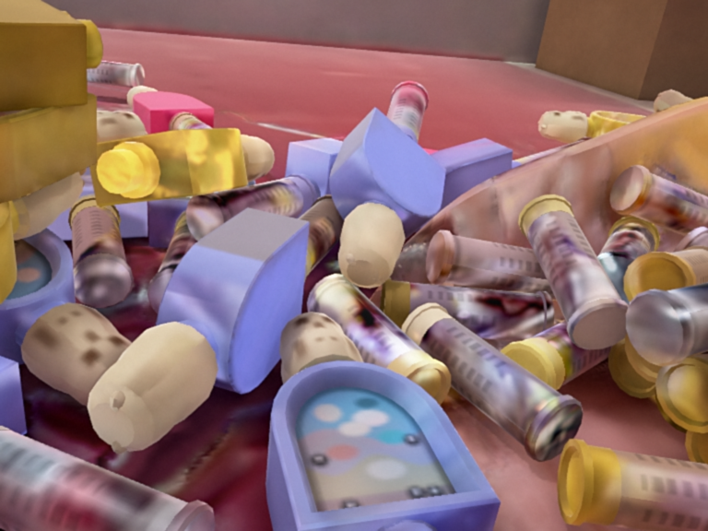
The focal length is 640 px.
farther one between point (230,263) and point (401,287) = point (401,287)
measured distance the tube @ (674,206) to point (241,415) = 211 millimeters
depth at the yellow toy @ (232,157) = 280 millimeters
